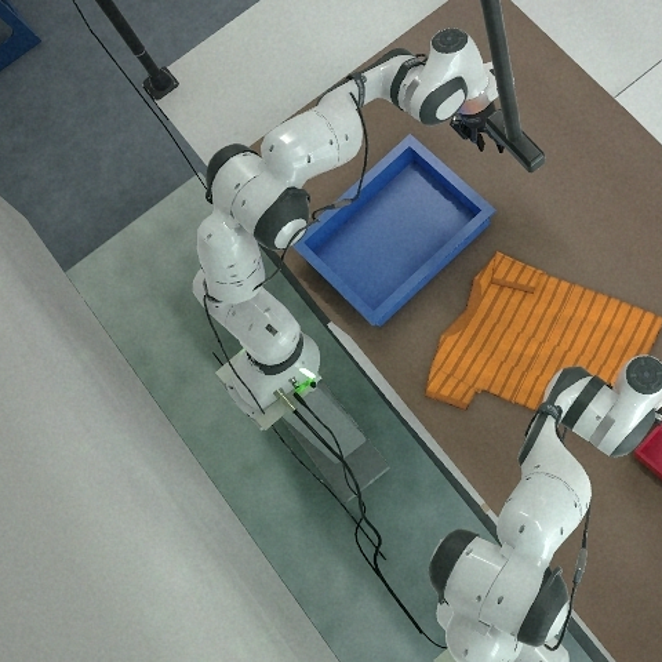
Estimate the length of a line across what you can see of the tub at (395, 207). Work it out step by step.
Physical size ≈ 36.6 cm
Edges: (333, 286), (454, 173)
Size in the image = √((454 − 333)² + (286 − 173)²) = 166 px
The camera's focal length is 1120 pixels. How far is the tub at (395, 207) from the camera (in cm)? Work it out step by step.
Distance = focal length × physical size / size in the image = 1120 × 36.6 / 166 = 246.9 cm
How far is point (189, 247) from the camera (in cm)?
344.3
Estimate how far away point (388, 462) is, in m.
3.130
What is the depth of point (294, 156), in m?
1.926
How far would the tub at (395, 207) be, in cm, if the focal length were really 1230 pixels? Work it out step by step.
Distance = focal length × physical size / size in the image = 1230 × 36.6 / 166 = 271.2 cm
